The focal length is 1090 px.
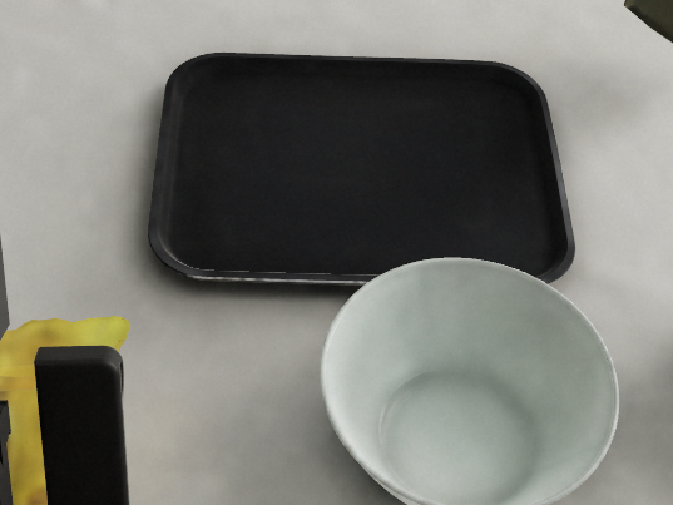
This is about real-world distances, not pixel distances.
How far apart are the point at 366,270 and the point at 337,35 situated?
0.17 meters

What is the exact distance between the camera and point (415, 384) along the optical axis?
18.76 inches

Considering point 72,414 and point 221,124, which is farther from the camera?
point 221,124

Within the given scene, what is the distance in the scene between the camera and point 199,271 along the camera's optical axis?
50.5cm

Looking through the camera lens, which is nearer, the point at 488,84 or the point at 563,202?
the point at 563,202

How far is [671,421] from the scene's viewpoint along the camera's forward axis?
0.48 m

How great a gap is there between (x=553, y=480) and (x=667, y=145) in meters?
0.24

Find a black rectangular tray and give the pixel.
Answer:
(308, 172)

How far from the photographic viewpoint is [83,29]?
24.68 inches

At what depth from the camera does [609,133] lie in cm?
59.1

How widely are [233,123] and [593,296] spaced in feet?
0.68

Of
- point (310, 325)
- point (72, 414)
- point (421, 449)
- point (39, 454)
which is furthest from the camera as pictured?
point (310, 325)

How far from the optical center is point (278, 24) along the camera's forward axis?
2.088 ft

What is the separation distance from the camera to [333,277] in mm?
505

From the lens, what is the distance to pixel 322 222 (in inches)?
21.23

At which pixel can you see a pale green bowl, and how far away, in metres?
(438,430), 0.464 metres

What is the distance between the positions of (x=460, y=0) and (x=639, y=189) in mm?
173

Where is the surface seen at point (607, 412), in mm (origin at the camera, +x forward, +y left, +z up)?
(419, -105, -63)

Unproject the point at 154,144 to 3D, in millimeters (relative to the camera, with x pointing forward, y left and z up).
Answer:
(572, 95, 56)
